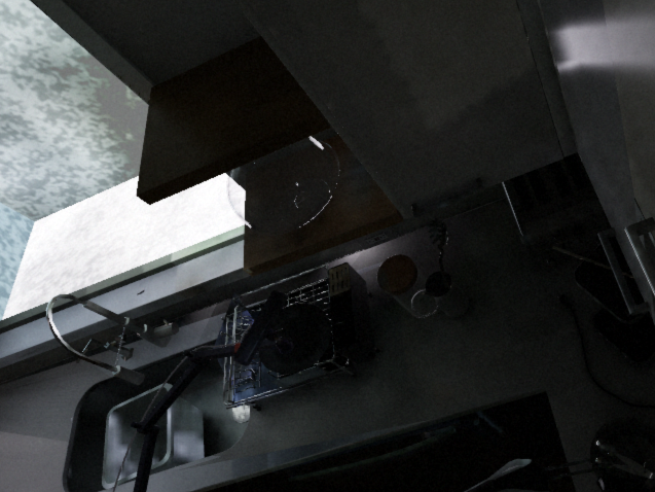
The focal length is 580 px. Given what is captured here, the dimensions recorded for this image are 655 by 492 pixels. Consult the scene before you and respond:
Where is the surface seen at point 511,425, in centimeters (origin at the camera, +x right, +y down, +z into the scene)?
(58.7, 56.4, 178.9)

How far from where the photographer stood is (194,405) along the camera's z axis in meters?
2.375

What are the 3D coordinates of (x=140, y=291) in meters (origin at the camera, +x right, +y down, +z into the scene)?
(-0.636, 0.153, 2.218)

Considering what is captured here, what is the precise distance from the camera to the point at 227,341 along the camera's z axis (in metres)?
2.051

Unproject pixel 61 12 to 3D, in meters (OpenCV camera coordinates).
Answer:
(-0.520, -0.472, 1.258)

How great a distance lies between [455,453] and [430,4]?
1.514 metres

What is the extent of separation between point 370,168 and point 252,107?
0.872 feet

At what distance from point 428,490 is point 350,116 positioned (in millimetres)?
1881

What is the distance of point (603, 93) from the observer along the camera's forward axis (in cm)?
60.6

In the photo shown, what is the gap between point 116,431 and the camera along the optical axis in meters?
2.243

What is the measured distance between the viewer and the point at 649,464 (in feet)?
4.196

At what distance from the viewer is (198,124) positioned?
126.0 cm

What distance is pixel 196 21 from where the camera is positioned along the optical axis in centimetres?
128.8

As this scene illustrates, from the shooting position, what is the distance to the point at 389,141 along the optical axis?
3.779ft

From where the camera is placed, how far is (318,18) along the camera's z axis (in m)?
0.918
